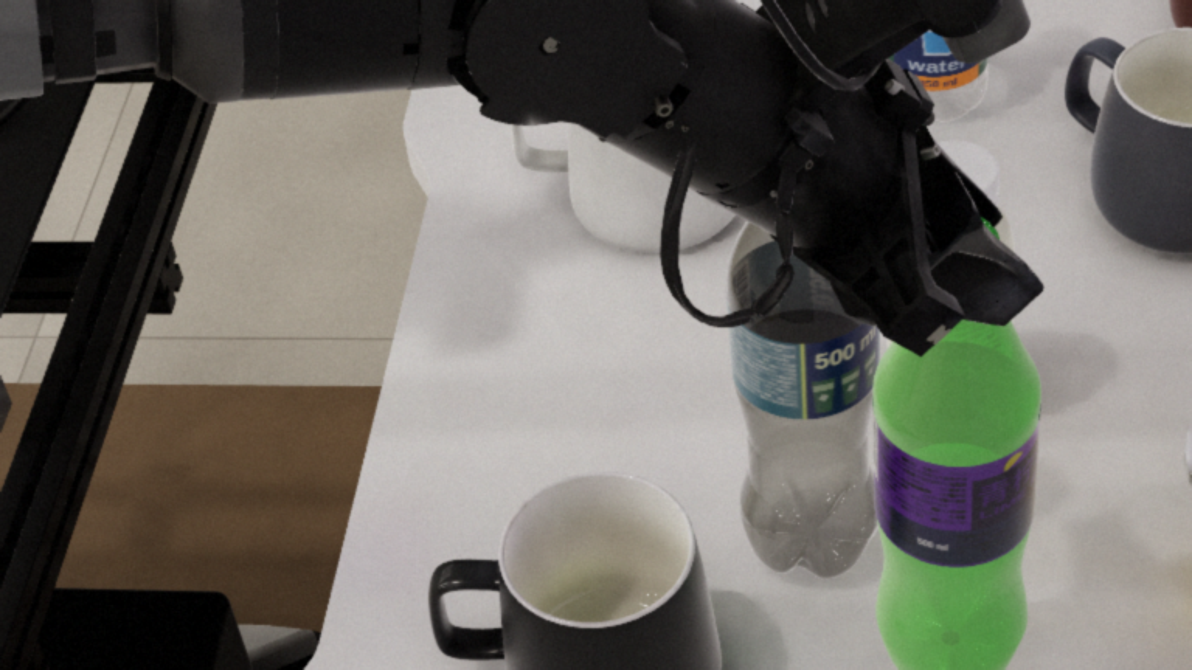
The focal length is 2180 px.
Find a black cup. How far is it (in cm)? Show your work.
Pixel: (576, 591)
Edges: (434, 570), (704, 570)
Span in the image = 704 - 434 = 270 px
Actual span ≈ 11.3 cm
Distance from the camera = focal length · actual span / span in the image = 2180 · 11.3 / 270 = 91.2 cm
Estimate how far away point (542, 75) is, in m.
0.616
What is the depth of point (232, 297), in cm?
217.9
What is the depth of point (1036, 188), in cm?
115.4
